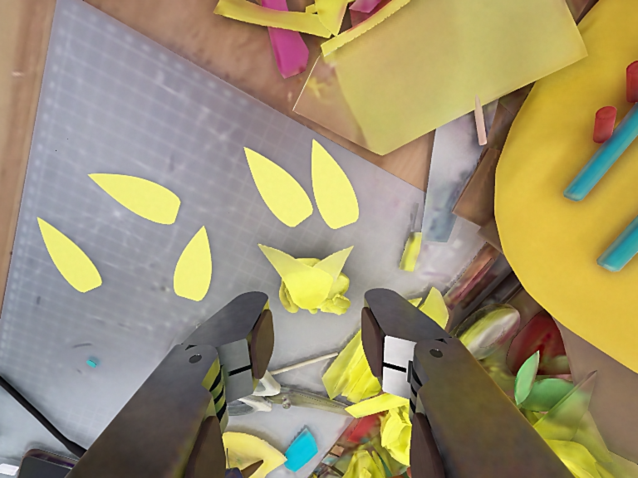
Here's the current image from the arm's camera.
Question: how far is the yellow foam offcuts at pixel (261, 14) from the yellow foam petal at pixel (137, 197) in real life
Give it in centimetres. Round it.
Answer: 13 centimetres

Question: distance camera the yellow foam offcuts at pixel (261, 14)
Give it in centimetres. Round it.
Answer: 15 centimetres

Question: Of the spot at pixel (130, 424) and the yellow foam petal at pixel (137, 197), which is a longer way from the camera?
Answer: the yellow foam petal at pixel (137, 197)

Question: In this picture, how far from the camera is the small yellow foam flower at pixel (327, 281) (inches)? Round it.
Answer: 7 inches

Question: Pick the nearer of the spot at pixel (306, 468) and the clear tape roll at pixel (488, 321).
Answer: the clear tape roll at pixel (488, 321)

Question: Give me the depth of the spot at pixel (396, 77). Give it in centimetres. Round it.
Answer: 15 centimetres

